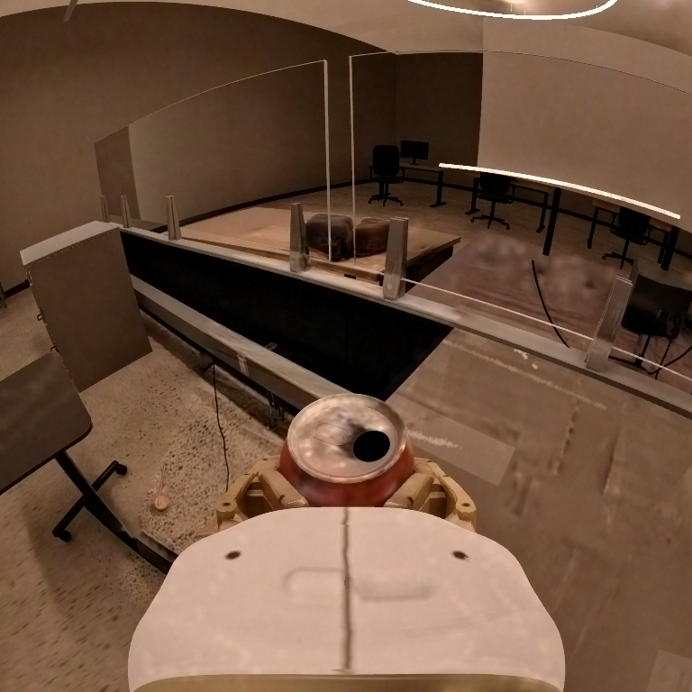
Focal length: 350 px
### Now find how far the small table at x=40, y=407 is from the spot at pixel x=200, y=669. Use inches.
44 inches.

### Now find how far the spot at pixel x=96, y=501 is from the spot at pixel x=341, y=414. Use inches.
43 inches.

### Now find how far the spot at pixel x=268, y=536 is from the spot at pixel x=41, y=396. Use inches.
45 inches.

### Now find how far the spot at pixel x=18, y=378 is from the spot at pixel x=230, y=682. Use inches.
54 inches.

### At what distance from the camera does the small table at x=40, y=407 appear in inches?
29 inches.

